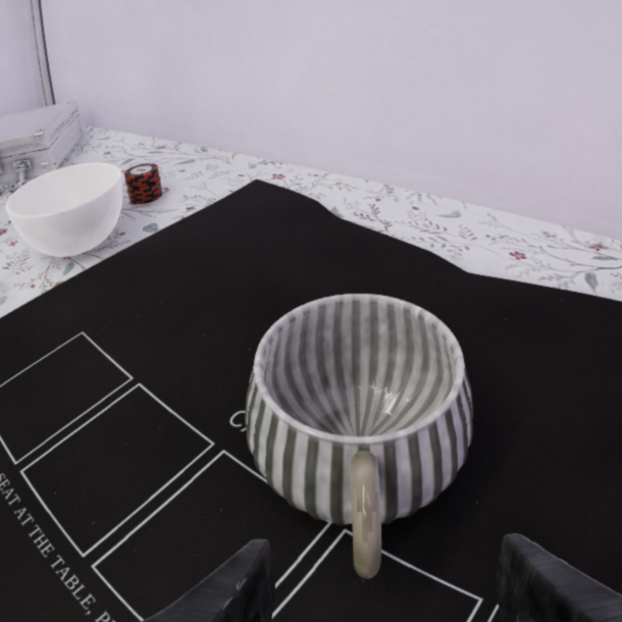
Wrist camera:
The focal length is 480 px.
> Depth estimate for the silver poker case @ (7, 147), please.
Roughly 564 mm.
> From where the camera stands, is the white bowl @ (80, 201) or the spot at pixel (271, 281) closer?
The spot at pixel (271, 281).
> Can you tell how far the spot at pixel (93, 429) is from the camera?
Roughly 259 mm.
